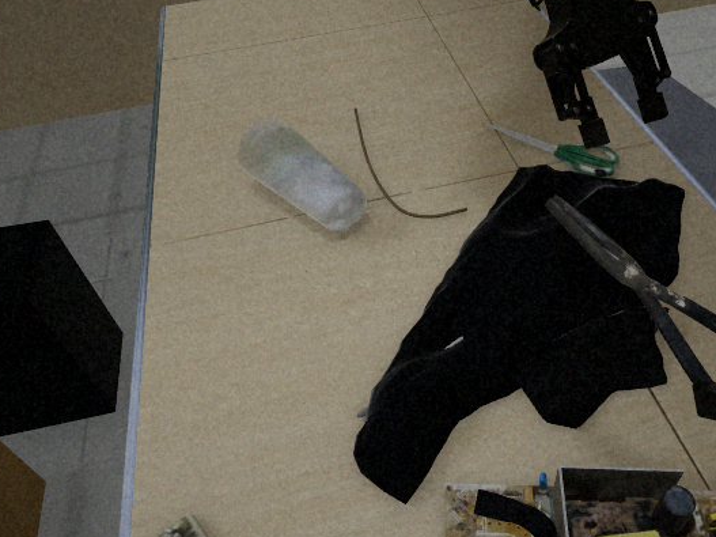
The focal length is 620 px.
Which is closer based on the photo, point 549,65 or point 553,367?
point 549,65

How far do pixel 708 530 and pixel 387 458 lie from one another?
228mm

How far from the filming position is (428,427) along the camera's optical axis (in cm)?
47.2

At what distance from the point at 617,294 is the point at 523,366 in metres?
0.118

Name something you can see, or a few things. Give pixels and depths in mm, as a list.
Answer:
- black curved strip (526, 513): 429 mm
- small black cloth (576, 365): 501 mm
- translucent plastic cup (329, 189): 631 mm
- green scissors (580, 152): 698 mm

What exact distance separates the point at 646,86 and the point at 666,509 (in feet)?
0.947

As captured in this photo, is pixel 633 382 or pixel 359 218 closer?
pixel 633 382

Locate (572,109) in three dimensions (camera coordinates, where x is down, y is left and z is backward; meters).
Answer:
(-0.105, -0.143, -0.401)

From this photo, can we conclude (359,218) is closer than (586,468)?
No

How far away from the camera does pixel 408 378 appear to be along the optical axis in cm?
49.0

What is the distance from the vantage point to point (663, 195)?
625 mm

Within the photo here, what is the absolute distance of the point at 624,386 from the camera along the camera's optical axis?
0.491m

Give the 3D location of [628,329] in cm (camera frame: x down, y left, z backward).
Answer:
(5.2, -23.0, -51.0)

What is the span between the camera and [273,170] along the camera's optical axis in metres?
0.670

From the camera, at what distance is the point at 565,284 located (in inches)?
20.98

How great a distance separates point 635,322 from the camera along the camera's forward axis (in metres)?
0.512

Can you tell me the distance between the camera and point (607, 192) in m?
0.605

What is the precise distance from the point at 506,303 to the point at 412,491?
179 millimetres
